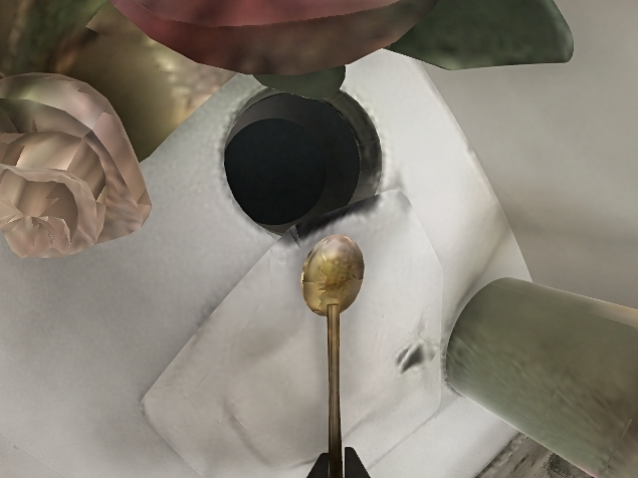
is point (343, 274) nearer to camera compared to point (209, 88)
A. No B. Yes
A
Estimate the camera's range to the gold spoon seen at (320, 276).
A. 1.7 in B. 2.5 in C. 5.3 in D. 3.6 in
D
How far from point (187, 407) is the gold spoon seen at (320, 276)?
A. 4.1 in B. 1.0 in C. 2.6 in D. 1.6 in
C
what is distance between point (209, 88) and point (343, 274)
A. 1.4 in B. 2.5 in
B
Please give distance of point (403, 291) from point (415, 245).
0.7 in.
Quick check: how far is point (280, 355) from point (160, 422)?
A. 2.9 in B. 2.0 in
B
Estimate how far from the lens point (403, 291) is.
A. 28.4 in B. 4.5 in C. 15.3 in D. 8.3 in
B
